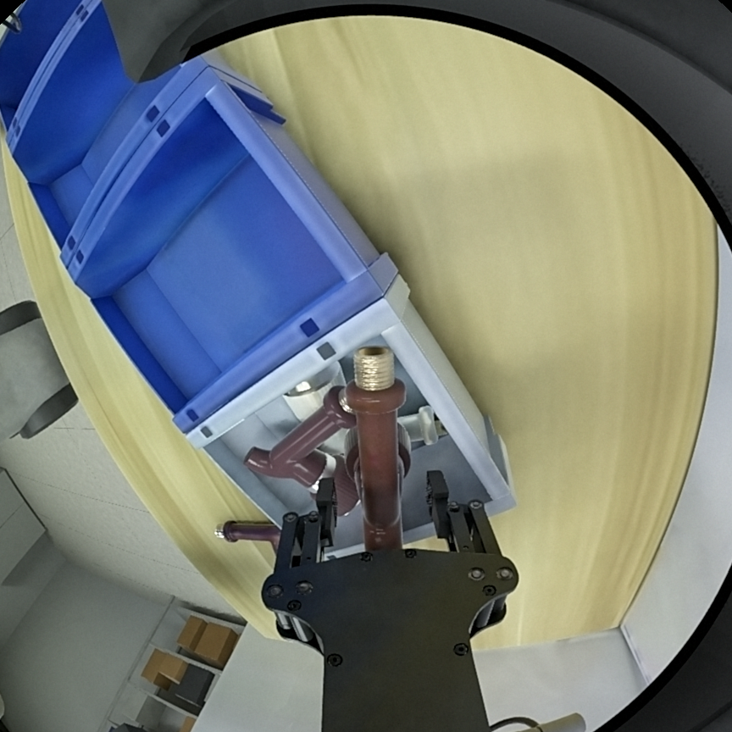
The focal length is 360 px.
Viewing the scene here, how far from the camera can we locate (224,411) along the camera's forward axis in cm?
16.8

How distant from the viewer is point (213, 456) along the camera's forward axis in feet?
0.735

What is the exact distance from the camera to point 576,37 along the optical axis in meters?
0.009

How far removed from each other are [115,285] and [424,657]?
271 millimetres

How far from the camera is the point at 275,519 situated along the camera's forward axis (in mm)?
240

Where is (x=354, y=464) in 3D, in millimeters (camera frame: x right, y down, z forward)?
(-6, 54, 189)

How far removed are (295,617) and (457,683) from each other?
55mm

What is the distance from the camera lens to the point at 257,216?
19.8cm

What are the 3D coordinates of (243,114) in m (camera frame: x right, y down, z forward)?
(-0.047, -0.096, 0.107)

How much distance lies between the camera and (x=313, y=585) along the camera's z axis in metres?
0.105

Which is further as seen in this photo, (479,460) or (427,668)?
(479,460)

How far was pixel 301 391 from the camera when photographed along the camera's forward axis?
7.78 inches

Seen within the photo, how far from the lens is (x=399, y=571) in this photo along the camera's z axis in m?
0.109

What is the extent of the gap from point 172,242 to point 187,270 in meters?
0.024

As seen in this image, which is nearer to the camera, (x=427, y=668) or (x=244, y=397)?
(x=427, y=668)

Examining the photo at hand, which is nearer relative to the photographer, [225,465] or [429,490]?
[429,490]

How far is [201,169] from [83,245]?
77 mm
